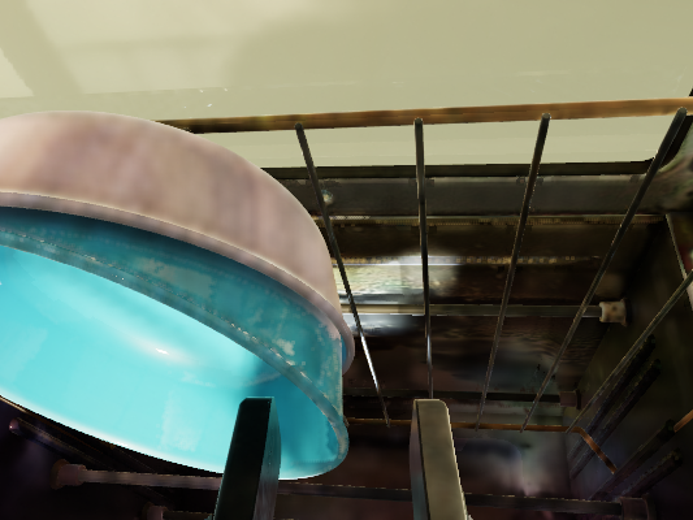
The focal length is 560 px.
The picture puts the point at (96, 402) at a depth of 18 cm.
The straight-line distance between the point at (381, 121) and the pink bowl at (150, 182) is 5 cm.
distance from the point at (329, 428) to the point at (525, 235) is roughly 17 cm
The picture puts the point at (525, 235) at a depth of 28 cm.
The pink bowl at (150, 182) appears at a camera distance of 10 cm.
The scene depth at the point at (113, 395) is 19 cm.
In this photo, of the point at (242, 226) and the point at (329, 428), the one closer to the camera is the point at (242, 226).
